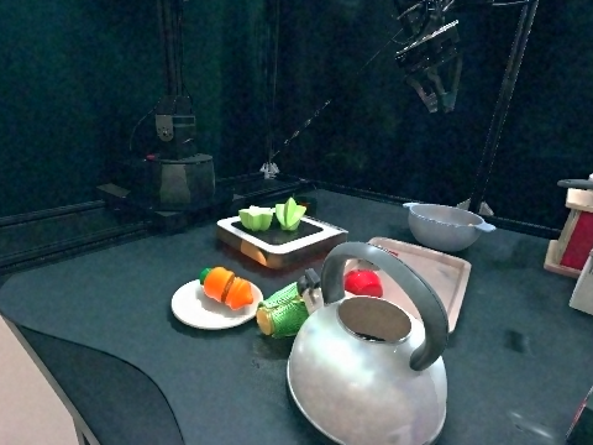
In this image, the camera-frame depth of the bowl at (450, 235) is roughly 0.510 metres.
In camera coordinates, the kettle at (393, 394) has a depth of 0.194 metres.
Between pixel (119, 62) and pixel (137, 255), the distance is 0.489 metres.
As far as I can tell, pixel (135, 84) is 0.678 metres from the camera.
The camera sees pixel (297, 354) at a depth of 0.234 metres.
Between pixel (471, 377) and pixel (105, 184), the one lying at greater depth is pixel (105, 184).
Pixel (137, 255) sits 0.441 metres from the camera.
